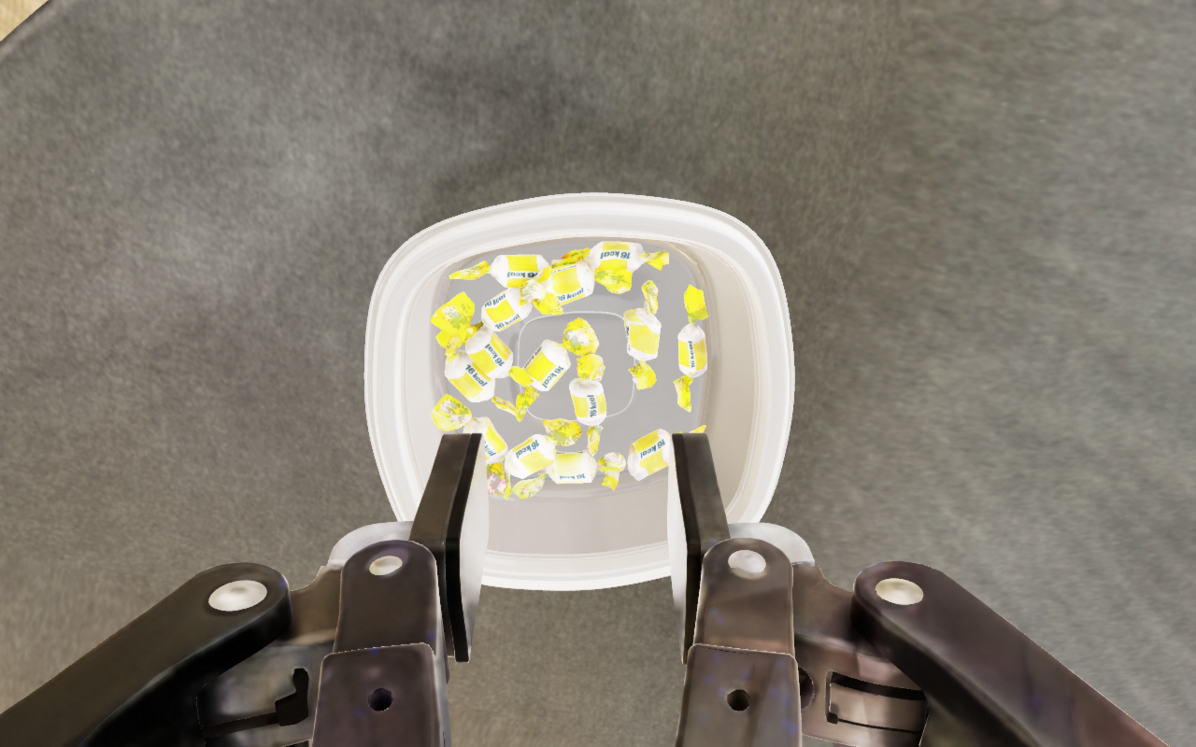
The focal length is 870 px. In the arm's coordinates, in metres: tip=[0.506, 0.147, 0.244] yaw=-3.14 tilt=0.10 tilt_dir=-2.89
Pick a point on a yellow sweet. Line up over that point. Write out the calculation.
Yellow sweet: pixel (591, 401)
Going straight down, the gripper lands at: (542, 240)
Offset right in the image ≈ 0.023 m
Offset up in the image ≈ -0.085 m
Image right, in the arm's axes = (cos(yaw), sin(yaw)) = (cos(-3.14), sin(-3.14)) = (-1.000, -0.002)
Image up, in the arm's axes = (-sin(yaw), cos(yaw)) = (0.002, -1.000)
Move = offset right × image right + offset up × image up = 0.023 × (-1.000, -0.002) + (-0.085) × (0.002, -1.000) = (-0.023, 0.085) m
Target = tip + move = (0.506, 0.147) + (-0.023, 0.085) = (0.483, 0.232) m
Distance to move = √((-0.023)² + 0.085²) = 0.088 m
Already lined up (within 0.02 m)? 0.088 ≥ 0.02, so no
